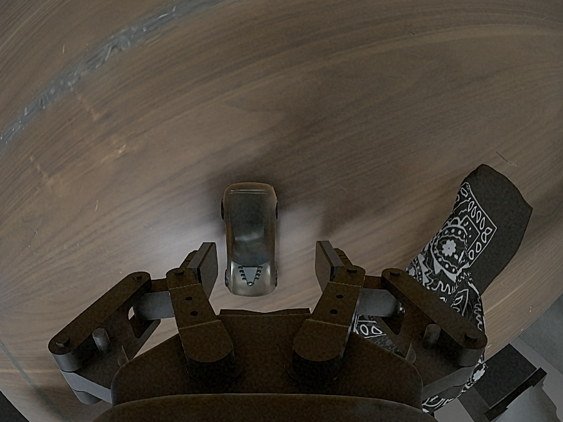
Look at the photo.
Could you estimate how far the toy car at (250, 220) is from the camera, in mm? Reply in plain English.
From the lens, the toy car at (250, 220) is about 156 mm away.
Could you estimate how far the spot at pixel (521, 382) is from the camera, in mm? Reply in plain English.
From the lens, the spot at pixel (521, 382) is about 306 mm away.
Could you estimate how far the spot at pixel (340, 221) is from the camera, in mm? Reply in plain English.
From the lens, the spot at pixel (340, 221) is about 183 mm away.
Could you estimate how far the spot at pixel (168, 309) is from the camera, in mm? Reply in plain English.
From the lens, the spot at pixel (168, 309) is about 104 mm away.
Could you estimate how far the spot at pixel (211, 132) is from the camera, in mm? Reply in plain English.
From the lens, the spot at pixel (211, 132) is about 162 mm away.
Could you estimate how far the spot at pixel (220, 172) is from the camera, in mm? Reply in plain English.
From the lens, the spot at pixel (220, 172) is about 169 mm away.
